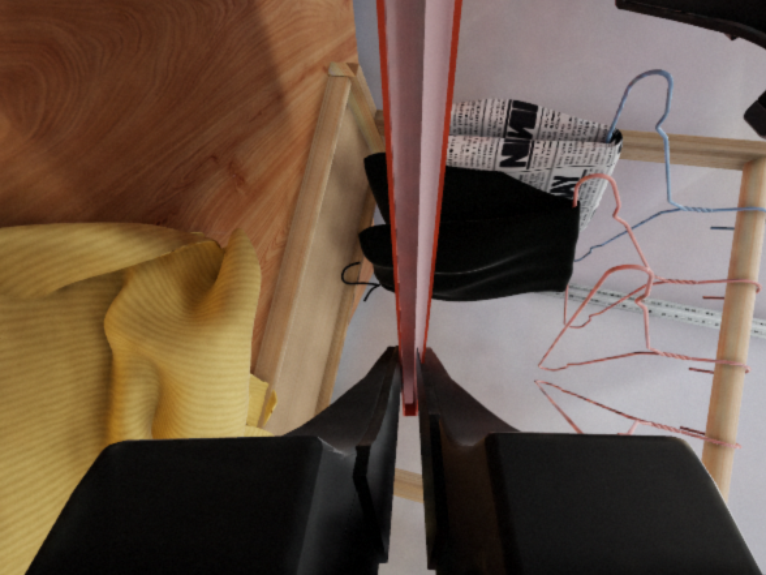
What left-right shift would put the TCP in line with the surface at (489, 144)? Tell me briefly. For the surface at (489, 144): 8.6 cm right.
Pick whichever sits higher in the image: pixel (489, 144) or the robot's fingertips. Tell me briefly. In the image, pixel (489, 144) appears higher than the robot's fingertips.
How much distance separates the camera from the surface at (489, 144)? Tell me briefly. Maybe 38.9 cm.
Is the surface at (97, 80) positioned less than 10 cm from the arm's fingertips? No
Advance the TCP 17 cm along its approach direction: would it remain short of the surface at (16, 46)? No
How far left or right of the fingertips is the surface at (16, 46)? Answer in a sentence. It's 18.5 cm left.
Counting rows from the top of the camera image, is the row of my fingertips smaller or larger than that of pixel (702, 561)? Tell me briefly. The row number is smaller for the fingertips.
